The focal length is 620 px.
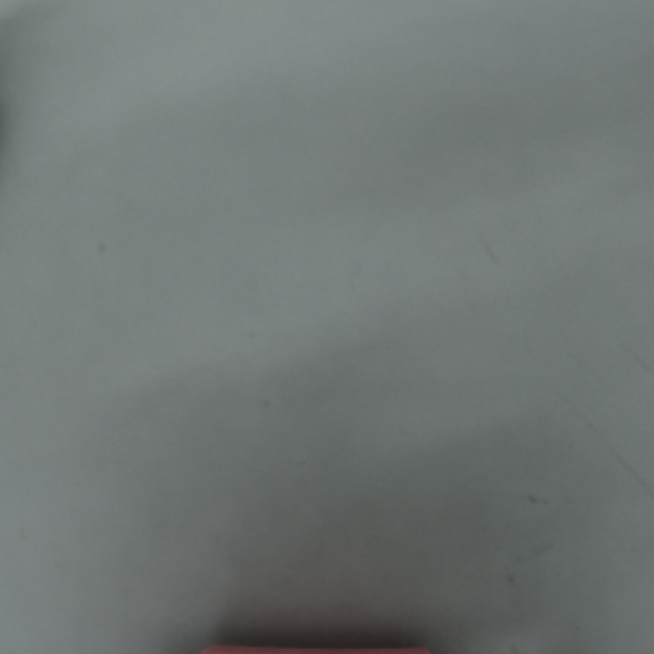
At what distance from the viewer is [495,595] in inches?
5.18

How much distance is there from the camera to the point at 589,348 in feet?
0.492

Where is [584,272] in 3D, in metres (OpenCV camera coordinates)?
(0.069, -0.015, 0.157)

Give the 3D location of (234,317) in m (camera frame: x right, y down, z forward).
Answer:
(-0.024, -0.002, 0.159)

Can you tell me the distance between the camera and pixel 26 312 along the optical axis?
0.164 meters

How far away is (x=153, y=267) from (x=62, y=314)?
0.029 meters

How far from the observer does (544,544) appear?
0.135 metres

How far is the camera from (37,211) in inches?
6.91

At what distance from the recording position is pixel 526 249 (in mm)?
161

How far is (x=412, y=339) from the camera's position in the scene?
154mm

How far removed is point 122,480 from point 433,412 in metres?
0.079

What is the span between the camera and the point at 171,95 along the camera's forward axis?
0.187m

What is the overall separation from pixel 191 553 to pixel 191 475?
0.062 feet

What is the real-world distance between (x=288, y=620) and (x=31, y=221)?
0.443 feet

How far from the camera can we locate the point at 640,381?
14.6cm

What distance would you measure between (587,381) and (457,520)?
48 mm

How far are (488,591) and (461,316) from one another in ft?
0.225

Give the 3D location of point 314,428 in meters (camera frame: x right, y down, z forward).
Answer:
(-0.003, 0.024, 0.148)

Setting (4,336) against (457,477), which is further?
(4,336)
